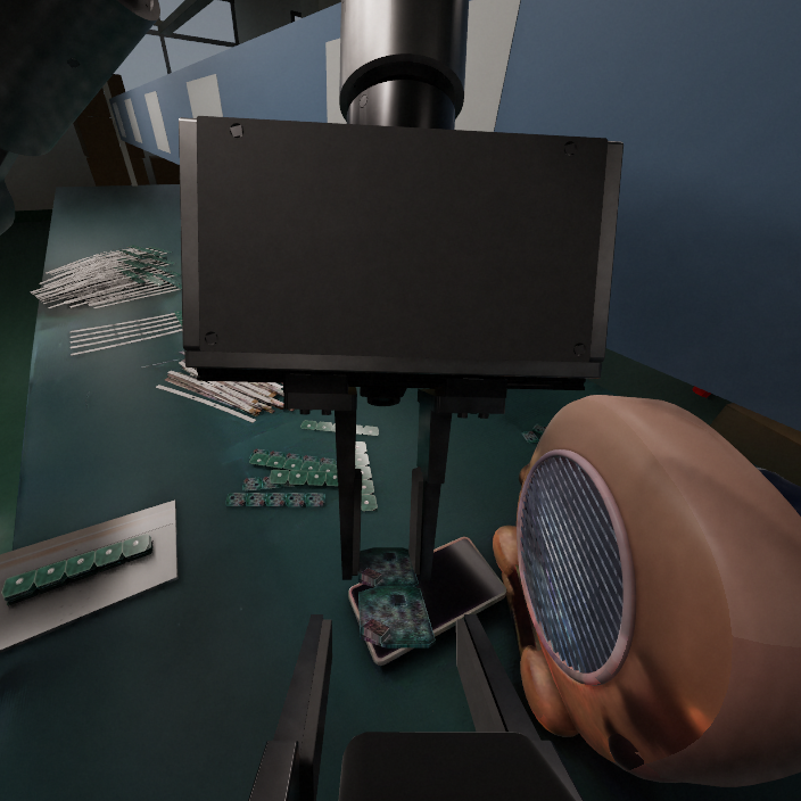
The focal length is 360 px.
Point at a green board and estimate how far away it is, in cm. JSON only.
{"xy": [388, 627], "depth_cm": 11.5}
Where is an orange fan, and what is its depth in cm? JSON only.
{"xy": [663, 616], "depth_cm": 21.8}
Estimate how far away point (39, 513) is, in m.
0.497
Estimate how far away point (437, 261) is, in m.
0.124
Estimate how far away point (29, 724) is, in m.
0.325
